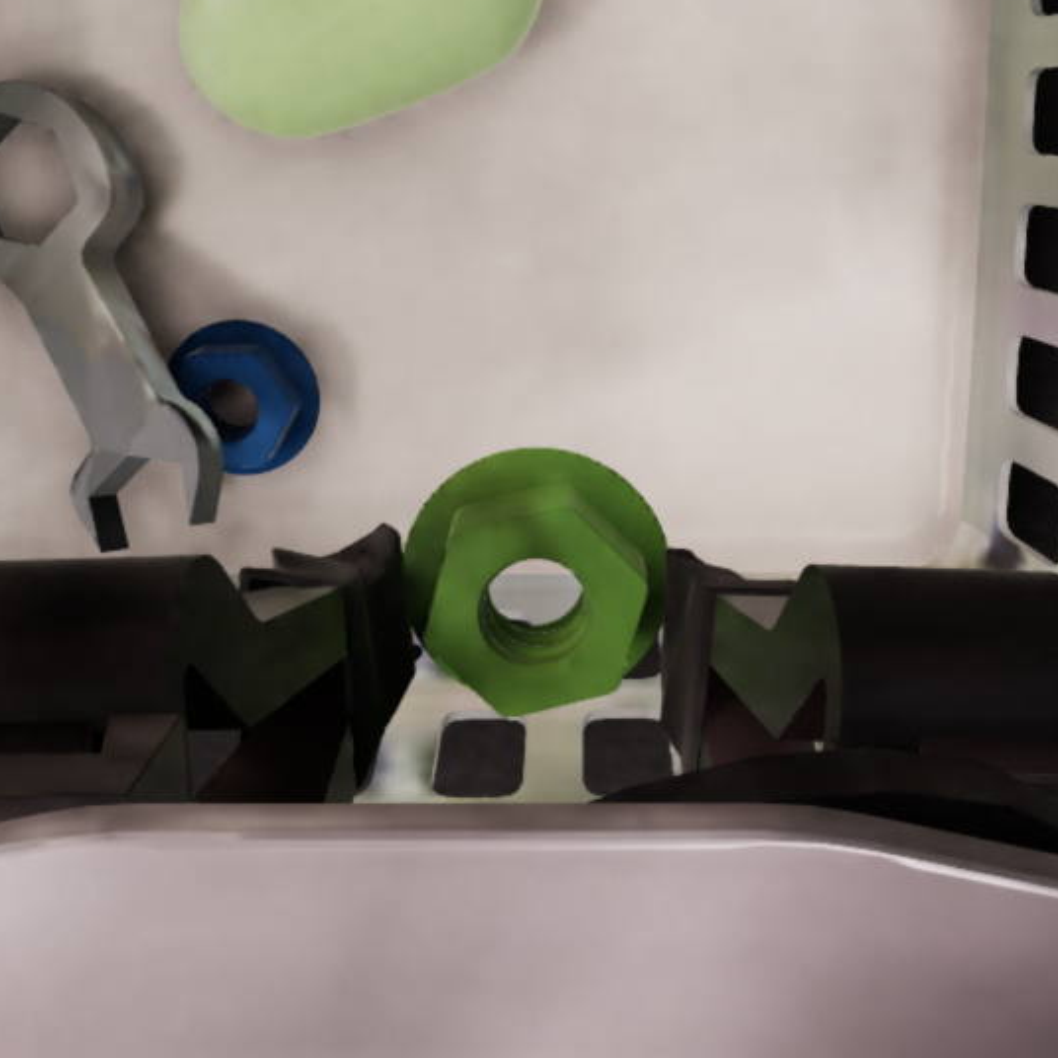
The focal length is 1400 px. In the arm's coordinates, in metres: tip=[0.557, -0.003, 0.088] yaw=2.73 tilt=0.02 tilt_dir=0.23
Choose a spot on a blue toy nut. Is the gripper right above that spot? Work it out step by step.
Blue toy nut: pixel (206, 356)
Where the gripper would land: (555, 402)
Error right in the image ≈ -0.070 m
Error up in the image ≈ 0.012 m
Image right, in the arm's axes = (cos(yaw), sin(yaw)) = (cos(2.73), sin(2.73)) = (-0.916, 0.400)
Image up, in the arm's axes = (-sin(yaw), cos(yaw)) = (-0.400, -0.916)
Move = error right × image right + error up × image up = -0.070 × (-0.916, 0.400) + 0.012 × (-0.400, -0.916) = (0.059, -0.039) m
Target = tip + move = (0.557, -0.003) + (0.059, -0.039) = (0.616, -0.042) m
Length of the move = √(0.059² + (-0.039)²) = 0.071 m
Lined up (within 0.02 m)? 0.071 ≥ 0.02, so no
